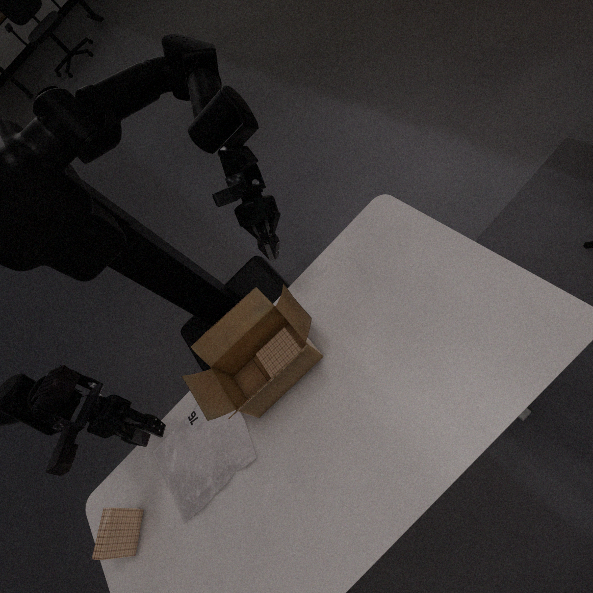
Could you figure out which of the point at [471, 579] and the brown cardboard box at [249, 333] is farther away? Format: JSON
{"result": "point at [471, 579]"}

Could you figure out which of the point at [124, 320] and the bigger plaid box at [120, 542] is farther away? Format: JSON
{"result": "point at [124, 320]"}

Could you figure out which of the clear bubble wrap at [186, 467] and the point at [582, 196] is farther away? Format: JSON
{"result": "point at [582, 196]"}

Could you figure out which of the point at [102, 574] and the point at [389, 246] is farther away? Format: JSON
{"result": "point at [102, 574]"}

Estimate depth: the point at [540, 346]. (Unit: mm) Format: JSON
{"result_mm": 766}

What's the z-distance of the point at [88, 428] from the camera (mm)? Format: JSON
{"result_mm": 769}

